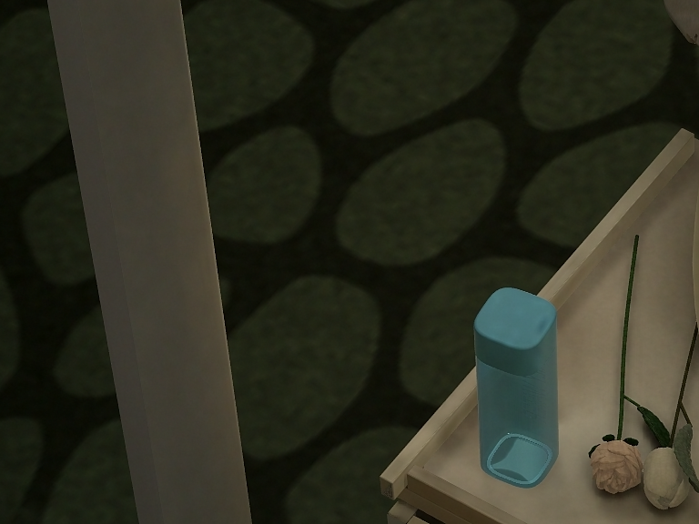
- Looking at this photo, is the spot at pixel [617, 119] farther from the camera than the pink rose @ [612, 459]? Return a boolean.
- true
- Looking at this photo, is the light blue water bottle @ [514, 448] farther from the camera than the spot at pixel [372, 433]? Return a boolean.
- false
- Looking at this photo, is the spot at pixel [698, 314] farther from the camera than the spot at pixel [312, 498]? Return a boolean.
- false
